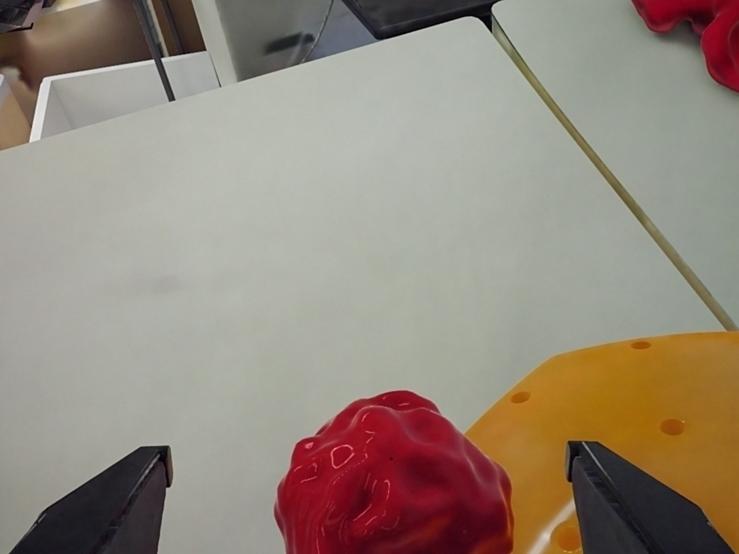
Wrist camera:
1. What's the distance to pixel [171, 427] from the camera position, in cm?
Maybe 42.9 centimeters.
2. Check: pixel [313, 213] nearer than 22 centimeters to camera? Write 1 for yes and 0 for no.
0
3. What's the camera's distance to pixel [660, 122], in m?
Around 0.543 meters.
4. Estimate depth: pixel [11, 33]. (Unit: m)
I'd say 1.733 meters.
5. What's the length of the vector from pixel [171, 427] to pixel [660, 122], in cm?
Somewhere around 35.4 centimeters.
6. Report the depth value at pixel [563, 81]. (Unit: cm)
I'd estimate 58.1 centimeters.
